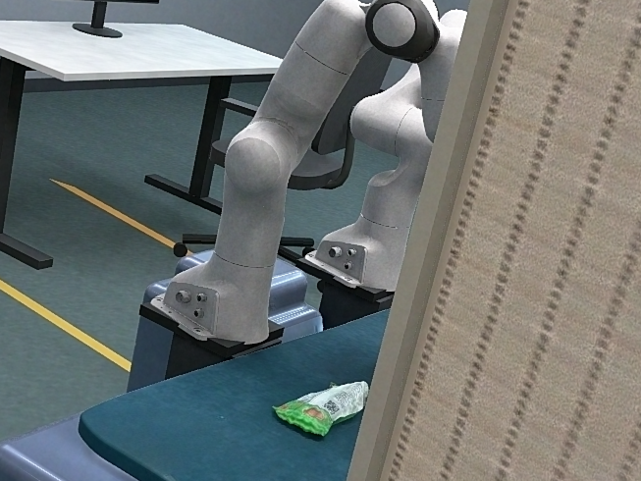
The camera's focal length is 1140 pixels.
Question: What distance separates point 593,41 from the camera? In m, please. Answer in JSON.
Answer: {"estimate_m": 1.10}

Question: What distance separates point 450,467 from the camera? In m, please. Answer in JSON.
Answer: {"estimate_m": 1.26}

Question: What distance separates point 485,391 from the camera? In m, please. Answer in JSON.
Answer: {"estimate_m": 1.22}

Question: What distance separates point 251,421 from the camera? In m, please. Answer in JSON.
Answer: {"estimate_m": 1.78}

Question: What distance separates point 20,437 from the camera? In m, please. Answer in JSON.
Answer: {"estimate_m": 2.45}

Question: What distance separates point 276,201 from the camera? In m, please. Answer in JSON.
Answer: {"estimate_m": 1.94}

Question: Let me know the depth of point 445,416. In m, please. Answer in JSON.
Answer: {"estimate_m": 1.26}

